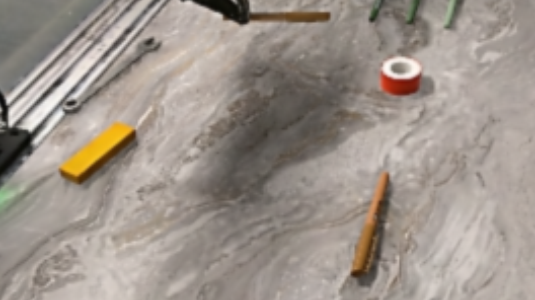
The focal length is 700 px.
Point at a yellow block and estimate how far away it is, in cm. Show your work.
Position in the image: (112, 138)
Endpoints: (66, 178), (130, 127)
Apparent span = √((130 − 66)² + (178 − 127)²) = 82 px
Actual span ≈ 9.0 cm
Distance from the camera = focal length × actual span / apparent span = 700 × 9.0 / 82 = 76.8 cm
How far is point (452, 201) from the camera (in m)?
0.70
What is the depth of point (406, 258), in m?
0.65
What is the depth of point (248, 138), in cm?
79.1
